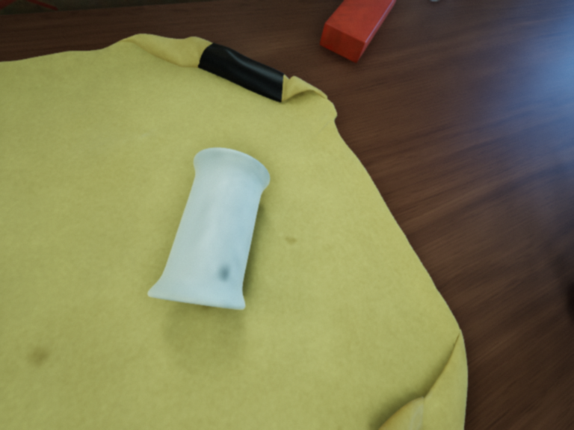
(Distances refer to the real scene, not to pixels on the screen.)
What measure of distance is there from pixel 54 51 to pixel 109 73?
0.03 meters

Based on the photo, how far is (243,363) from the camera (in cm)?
8.2

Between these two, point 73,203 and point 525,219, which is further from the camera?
point 525,219

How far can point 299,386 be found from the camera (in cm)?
8.2

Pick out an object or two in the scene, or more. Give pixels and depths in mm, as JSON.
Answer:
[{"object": "white spool", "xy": [208, 260], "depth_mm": 67}, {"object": "red block", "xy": [360, 19], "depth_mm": 151}]

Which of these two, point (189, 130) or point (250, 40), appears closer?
point (189, 130)

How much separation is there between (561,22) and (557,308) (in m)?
0.29

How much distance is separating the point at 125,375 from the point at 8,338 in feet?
0.13

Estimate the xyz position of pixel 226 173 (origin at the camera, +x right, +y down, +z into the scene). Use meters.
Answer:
(-0.020, -0.014, 0.078)

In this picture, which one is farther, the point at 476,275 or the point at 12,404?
the point at 476,275

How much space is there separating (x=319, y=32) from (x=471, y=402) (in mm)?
217

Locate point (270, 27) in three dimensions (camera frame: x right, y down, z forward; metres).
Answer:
(-0.011, -0.126, 0.156)

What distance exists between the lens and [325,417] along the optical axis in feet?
0.26

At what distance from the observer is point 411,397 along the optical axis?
8.5 centimetres

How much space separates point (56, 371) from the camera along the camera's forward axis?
0.242 ft

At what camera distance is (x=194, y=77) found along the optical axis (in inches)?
5.00

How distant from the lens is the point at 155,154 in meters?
0.11

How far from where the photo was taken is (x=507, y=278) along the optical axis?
0.11m
